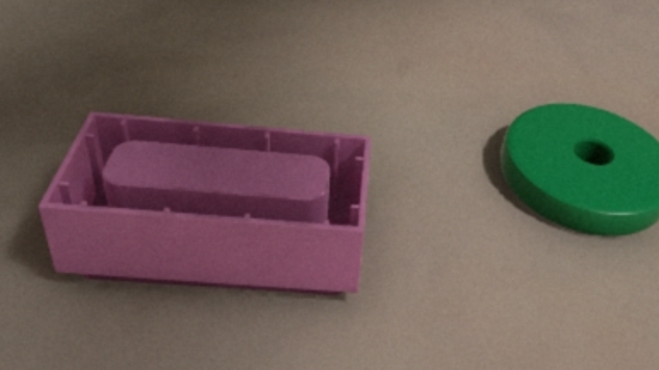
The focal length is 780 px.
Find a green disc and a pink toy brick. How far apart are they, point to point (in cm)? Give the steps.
Green disc: pixel (589, 166), depth ≈ 20.9 cm
Pink toy brick: pixel (186, 224), depth ≈ 15.6 cm
Offset in the image plane ≈ 9.1 cm
Depth offset = 20.9 - 15.6 = 5.3 cm
Distance = sqrt(offset in the image plane^2 + depth offset^2) = sqrt(9.1^2 + 5.3^2) = 10.5 cm
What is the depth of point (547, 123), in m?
0.221
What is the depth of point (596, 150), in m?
0.221
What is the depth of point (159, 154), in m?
0.169
